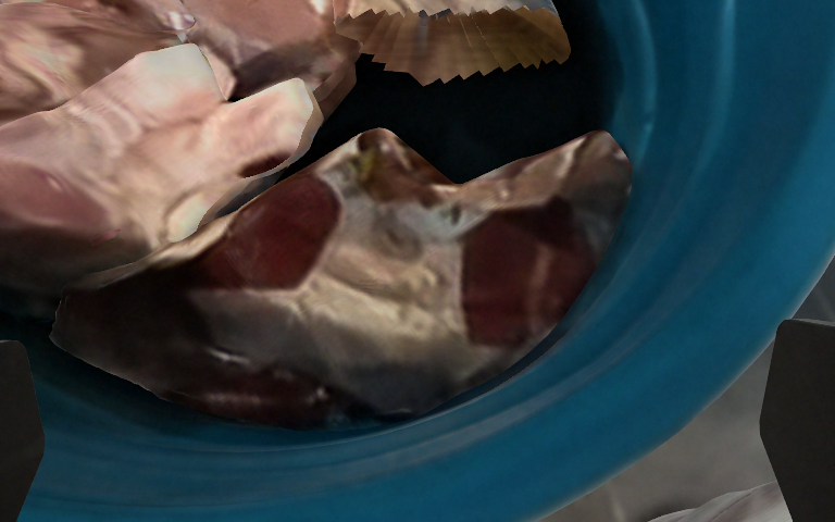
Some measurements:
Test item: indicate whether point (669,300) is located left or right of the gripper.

right

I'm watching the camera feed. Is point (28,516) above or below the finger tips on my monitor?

below

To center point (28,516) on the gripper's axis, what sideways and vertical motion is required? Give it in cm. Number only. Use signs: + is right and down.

(-8.3, +7.0)

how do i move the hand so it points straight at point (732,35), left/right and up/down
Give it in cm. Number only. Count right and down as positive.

(+11.1, -1.8)

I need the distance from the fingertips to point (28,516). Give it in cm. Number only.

12.4

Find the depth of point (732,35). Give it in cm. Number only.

26.6

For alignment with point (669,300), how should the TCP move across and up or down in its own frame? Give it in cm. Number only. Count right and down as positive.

(+7.0, +4.3)

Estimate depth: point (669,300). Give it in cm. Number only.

20.7

